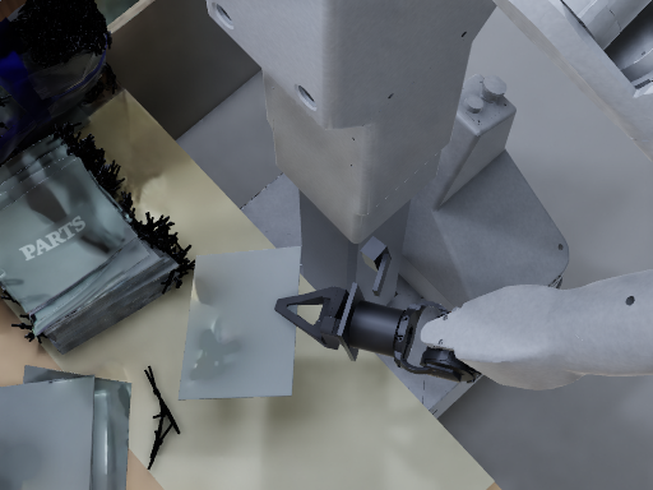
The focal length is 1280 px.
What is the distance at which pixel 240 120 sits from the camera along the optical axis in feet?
8.643

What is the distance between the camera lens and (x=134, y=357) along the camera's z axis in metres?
1.703

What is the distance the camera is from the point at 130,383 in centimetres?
169.0

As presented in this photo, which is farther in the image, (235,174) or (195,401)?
(235,174)

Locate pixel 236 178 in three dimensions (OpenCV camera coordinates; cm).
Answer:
(-18.3, -13.6, 259.1)

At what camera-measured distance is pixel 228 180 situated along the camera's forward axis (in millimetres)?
2589

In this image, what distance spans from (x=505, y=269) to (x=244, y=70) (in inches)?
31.00

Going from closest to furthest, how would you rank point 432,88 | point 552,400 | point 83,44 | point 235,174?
1. point 432,88
2. point 83,44
3. point 552,400
4. point 235,174

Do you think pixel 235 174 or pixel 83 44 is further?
pixel 235 174

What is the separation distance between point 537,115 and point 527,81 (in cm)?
8.1

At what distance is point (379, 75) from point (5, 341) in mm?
744

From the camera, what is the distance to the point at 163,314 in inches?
67.83

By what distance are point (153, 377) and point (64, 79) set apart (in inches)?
16.22

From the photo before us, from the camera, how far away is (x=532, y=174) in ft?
8.511

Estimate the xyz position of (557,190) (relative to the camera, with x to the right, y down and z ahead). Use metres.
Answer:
(0.469, -0.110, 2.582)

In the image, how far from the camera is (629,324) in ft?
4.100

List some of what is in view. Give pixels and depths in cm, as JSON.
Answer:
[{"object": "single flat bag", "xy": [226, 289], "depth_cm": 155.0}]

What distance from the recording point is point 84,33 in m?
1.661
